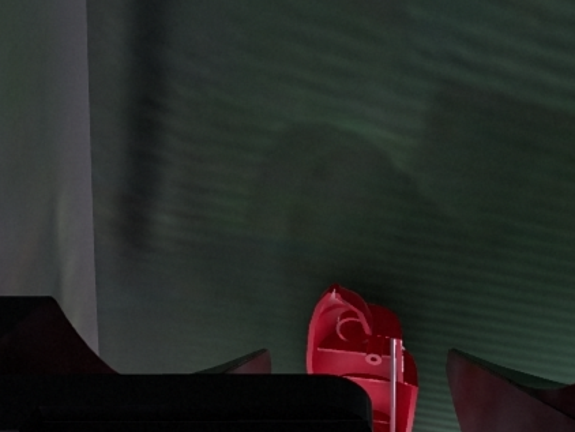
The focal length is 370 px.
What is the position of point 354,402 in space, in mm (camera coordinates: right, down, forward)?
(8, 17, 37)

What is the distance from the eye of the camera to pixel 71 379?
4.4 centimetres

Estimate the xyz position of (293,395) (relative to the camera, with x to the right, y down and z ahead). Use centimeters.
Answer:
(0.2, 1.6, 3.8)

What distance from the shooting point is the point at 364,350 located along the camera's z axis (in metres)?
0.15

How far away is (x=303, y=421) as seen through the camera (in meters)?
0.04

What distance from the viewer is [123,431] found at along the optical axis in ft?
0.13

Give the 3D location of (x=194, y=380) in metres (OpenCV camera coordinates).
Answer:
(-0.007, 0.015, 0.041)

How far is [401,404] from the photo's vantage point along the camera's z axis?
170 millimetres

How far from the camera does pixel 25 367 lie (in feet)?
0.18

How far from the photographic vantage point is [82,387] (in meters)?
0.04

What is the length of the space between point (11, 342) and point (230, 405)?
0.03m

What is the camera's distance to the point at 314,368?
156 mm

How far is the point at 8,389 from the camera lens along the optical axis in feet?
0.14
